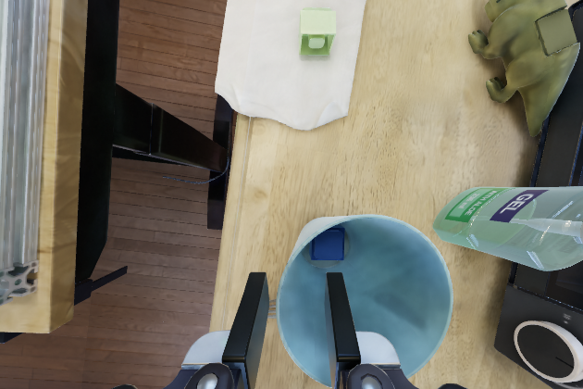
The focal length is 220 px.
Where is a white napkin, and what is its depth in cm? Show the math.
Position in the image: (251, 31)
Endpoints: (223, 27), (357, 50)
Span in pixels = √((357 − 223)² + (50 − 27)²) = 136 px
True span ≈ 13.9 cm
Distance from the camera = focal length × true span / span in pixels = 220 × 13.9 / 136 = 22.5 cm
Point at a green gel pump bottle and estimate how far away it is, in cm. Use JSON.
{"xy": [567, 222], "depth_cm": 13.9}
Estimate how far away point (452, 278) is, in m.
0.248
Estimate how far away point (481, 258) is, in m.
0.250
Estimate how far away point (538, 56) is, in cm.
19.3
